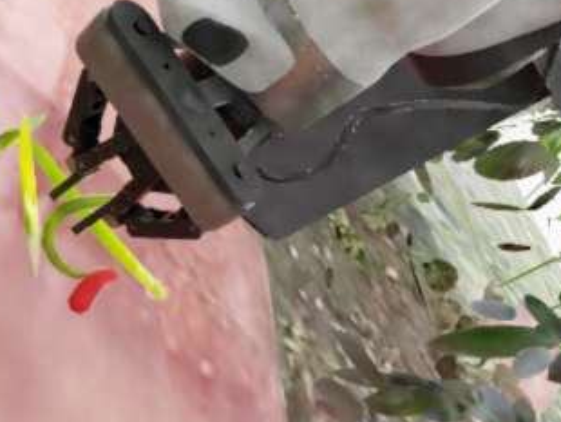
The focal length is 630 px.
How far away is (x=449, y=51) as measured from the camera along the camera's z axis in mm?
403

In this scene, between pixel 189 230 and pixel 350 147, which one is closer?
pixel 189 230

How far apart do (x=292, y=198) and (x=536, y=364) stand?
29.4 centimetres

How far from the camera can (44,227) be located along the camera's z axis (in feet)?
1.450

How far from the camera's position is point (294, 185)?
2.282 feet

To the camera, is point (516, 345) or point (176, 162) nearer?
point (176, 162)

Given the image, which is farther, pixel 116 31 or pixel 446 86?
pixel 446 86

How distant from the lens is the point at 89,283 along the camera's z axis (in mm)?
440

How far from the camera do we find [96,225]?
48.6 cm

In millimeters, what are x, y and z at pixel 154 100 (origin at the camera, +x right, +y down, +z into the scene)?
(-60, -53, 298)

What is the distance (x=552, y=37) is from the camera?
388mm

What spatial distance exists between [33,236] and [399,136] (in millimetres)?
384

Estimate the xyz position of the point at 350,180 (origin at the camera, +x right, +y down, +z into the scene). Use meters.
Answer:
(0.074, -0.034, 0.696)

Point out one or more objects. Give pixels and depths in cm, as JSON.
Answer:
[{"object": "curled green pepper", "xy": [73, 203], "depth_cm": 46.3}, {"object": "small red pepper", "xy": [85, 292], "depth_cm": 43.4}]

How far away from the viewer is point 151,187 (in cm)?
41.3

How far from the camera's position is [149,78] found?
294 mm

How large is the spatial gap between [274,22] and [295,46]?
16 mm

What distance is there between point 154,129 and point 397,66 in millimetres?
352
